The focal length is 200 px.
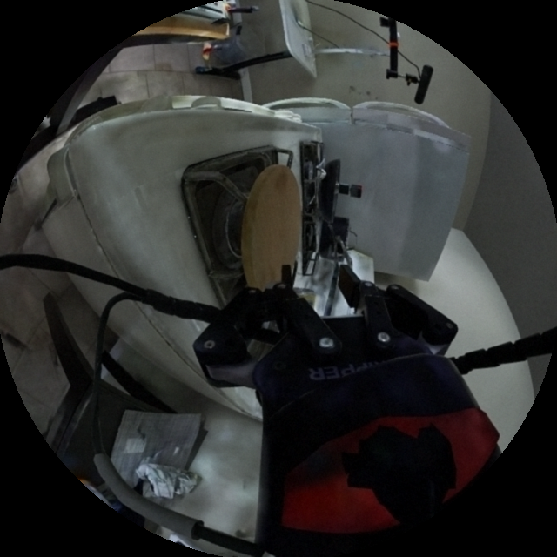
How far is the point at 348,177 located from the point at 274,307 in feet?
2.49

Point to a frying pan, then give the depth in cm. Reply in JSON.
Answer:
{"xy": [332, 165], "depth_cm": 45.4}

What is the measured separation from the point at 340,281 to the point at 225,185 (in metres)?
0.12

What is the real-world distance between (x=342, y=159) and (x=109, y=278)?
2.653ft

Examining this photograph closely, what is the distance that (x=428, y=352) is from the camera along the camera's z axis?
67 millimetres

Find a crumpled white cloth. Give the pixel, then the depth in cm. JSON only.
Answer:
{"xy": [180, 475], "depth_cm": 29.7}

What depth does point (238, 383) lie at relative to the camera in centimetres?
7.6

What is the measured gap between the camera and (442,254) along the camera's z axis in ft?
3.81

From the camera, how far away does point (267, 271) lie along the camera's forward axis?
22.4 centimetres

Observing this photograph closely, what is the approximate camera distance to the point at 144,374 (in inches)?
27.02

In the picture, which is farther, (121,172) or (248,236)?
(248,236)

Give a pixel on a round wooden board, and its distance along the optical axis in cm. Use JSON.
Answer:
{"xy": [262, 261], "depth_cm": 20.4}

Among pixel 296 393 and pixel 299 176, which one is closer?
pixel 296 393

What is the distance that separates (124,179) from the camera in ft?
0.26

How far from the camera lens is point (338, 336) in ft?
0.27

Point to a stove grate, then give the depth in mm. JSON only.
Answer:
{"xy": [197, 174], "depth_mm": 130}

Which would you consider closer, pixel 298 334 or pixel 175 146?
pixel 298 334

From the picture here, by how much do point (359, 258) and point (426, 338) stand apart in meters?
0.81

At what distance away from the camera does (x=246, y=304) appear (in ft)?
0.34

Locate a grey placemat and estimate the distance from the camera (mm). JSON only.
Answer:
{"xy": [142, 436], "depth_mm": 249}

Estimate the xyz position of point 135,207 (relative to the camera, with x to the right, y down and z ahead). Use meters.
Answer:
(-0.089, -0.044, 0.093)

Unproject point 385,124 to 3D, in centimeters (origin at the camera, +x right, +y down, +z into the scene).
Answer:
(39.4, -56.6, 48.1)
